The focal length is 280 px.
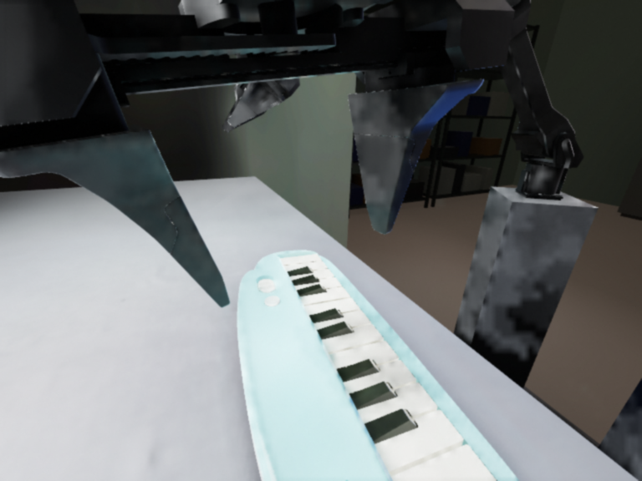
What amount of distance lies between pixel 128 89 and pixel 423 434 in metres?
0.15

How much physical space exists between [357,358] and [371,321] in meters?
0.04

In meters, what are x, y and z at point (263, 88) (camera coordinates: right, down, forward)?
(-0.076, -0.203, 0.378)

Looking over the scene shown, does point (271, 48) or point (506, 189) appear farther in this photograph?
point (506, 189)

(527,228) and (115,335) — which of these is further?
(527,228)

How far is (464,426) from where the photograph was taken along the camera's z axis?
120mm

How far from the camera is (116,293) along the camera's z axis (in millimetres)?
238

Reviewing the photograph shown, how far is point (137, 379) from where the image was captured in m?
0.16

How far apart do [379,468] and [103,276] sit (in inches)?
11.01

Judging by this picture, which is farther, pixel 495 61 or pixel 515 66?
pixel 515 66

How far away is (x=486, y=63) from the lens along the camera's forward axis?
112 mm

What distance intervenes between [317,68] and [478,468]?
157 mm

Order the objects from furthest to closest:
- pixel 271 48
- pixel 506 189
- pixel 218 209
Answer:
pixel 506 189
pixel 218 209
pixel 271 48

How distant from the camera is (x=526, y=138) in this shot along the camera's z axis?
1.753ft

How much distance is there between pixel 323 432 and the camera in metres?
0.11

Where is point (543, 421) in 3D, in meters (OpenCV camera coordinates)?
(0.112, 0.091, 0.142)

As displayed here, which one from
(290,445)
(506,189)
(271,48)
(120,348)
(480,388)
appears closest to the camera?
(271,48)

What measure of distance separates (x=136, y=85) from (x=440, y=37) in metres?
0.13

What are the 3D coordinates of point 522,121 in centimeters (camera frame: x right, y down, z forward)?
(38.1, -22.6, 53.8)

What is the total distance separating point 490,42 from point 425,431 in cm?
15.5

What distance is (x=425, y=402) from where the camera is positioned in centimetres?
12.7

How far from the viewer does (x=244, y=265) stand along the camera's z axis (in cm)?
28.8

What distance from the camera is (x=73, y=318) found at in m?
0.21
